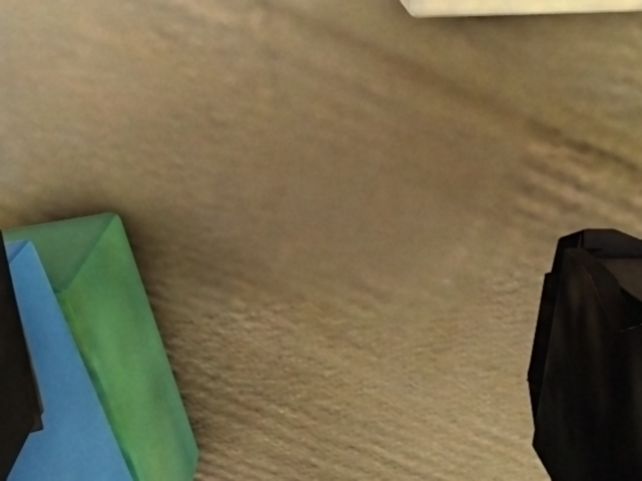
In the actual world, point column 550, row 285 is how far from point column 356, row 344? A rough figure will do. approx 8 cm
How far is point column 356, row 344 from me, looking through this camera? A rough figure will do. It's roughly 14 cm from the lens.
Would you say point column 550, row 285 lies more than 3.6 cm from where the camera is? yes
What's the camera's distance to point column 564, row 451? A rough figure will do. It's roughly 6 cm from the lens.
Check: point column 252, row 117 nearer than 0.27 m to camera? yes
